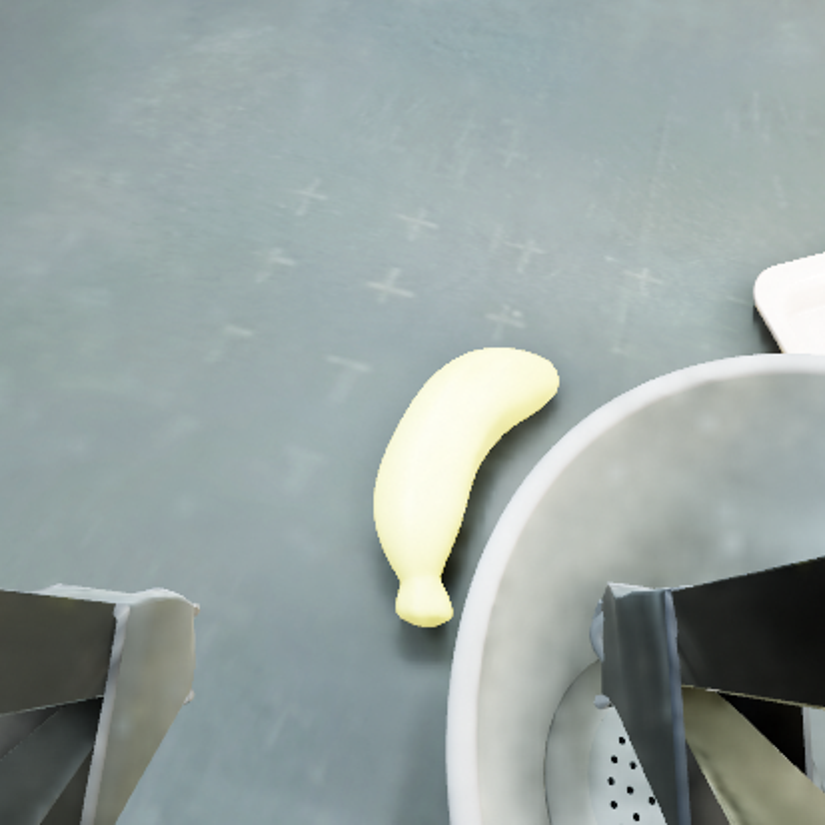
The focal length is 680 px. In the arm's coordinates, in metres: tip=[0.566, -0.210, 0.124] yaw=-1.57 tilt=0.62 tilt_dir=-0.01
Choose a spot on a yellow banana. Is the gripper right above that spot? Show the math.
Yellow banana: at (434, 446)
Going straight down, the gripper lands at: (413, 716)
Offset right in the picture ≈ 0.006 m
Offset up in the picture ≈ 0.065 m
Picture right, in the arm's axes = (cos(yaw), sin(yaw)) = (cos(-1.57), sin(-1.57)) = (0.001, -1.000)
Picture up, in the arm's axes = (-sin(yaw), cos(yaw)) = (1.000, 0.001)
Move = offset right × picture right + offset up × picture up = 0.006 × (0.001, -1.000) + 0.065 × (1.000, 0.001) = (0.065, -0.006) m
Goal = tip + move = (0.566, -0.210) + (0.065, -0.006) = (0.631, -0.216) m
Distance to move = √(0.065² + (-0.006)²) = 0.065 m
Lined up (within 0.02 m)? 0.065 ≥ 0.02, so no
